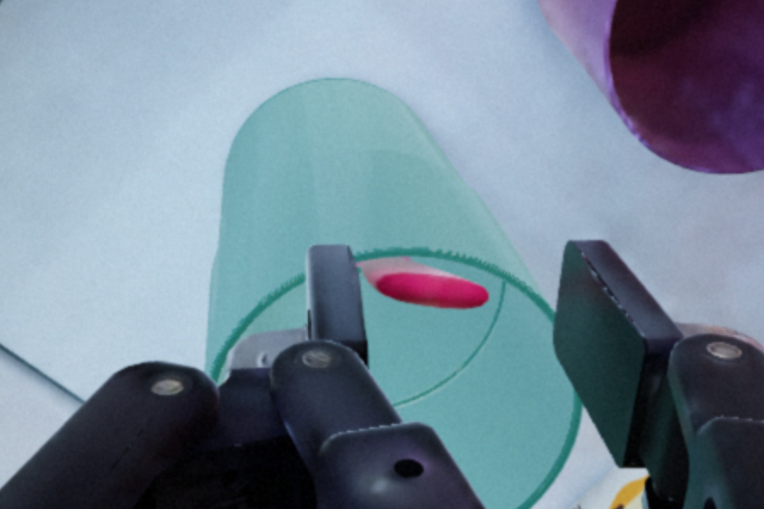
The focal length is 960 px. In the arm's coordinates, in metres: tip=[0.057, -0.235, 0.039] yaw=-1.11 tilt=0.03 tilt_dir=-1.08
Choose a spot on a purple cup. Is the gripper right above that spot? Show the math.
Purple cup: at (684, 41)
Spot straight below the gripper: (442, 273)
Error right in the picture ≈ 0.102 m
Error up in the picture ≈ 0.015 m
Picture right, in the arm's axes = (cos(yaw), sin(yaw)) = (cos(-1.11), sin(-1.11)) = (0.445, -0.896)
Picture up, in the arm's axes = (-sin(yaw), cos(yaw)) = (0.896, 0.445)
Move = error right * picture right + error up * picture up = 0.102 * (0.445, -0.896) + 0.015 * (0.896, 0.445) = (0.059, -0.085) m
Goal = tip + move = (0.057, -0.235) + (0.059, -0.085) = (0.116, -0.320) m
Length of the move = sqrt(0.059^2 + (-0.085)^2) = 0.103 m
Lined up (within 0.02 m)? 0.103 >= 0.02, so no
